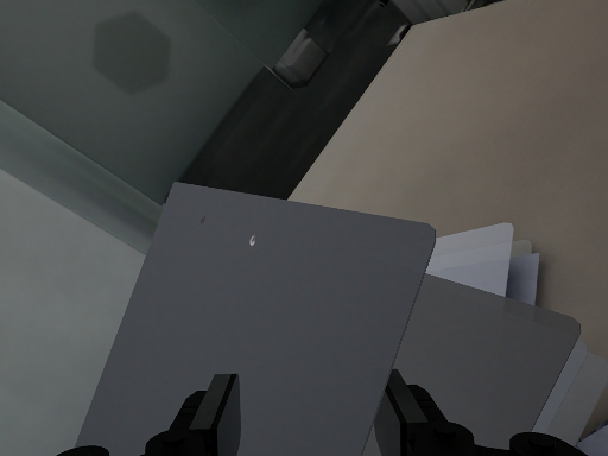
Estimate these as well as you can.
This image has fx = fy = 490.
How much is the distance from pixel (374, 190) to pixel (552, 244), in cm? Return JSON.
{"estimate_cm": 17}

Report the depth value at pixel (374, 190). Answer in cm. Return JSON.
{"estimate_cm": 40}

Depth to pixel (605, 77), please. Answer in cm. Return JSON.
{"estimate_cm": 28}

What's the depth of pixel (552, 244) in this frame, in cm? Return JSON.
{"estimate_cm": 24}

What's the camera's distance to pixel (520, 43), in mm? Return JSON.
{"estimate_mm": 360}

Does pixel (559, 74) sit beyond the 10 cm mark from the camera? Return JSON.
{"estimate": true}

